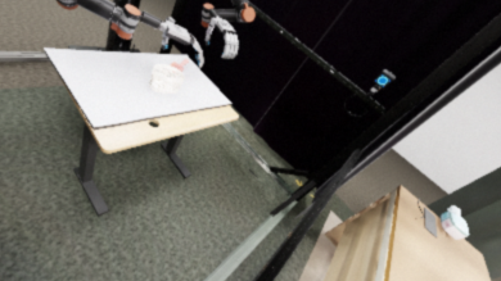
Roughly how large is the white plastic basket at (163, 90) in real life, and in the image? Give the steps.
Actual size ~ 15.0 cm
Opposite edges: (151, 76), (182, 83)
Size in the image = sqrt((182 - 151)**2 + (83 - 76)**2) = 32 px
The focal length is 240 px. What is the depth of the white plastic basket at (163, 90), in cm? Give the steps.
Distance = focal length * actual size / size in the image = 240 * 15.0 / 32 = 112.5 cm
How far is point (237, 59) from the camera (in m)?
2.499
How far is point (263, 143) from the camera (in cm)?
257.5
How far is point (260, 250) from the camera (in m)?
1.638
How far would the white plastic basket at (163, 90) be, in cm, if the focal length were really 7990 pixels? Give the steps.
Distance = focal length * actual size / size in the image = 7990 * 15.0 / 32 = 3745.3 cm
